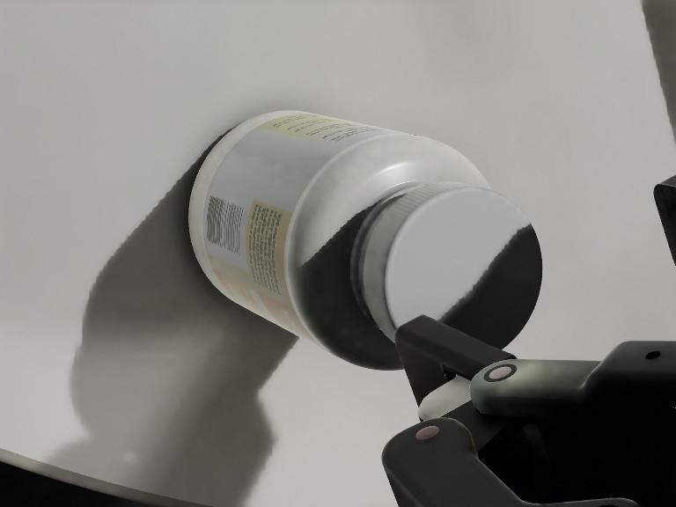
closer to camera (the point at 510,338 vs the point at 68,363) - the point at 510,338
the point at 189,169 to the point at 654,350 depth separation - 0.181 meters
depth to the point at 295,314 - 0.364 meters
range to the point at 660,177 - 0.487 meters
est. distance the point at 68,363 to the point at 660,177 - 0.198 meters
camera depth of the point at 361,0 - 0.432 meters
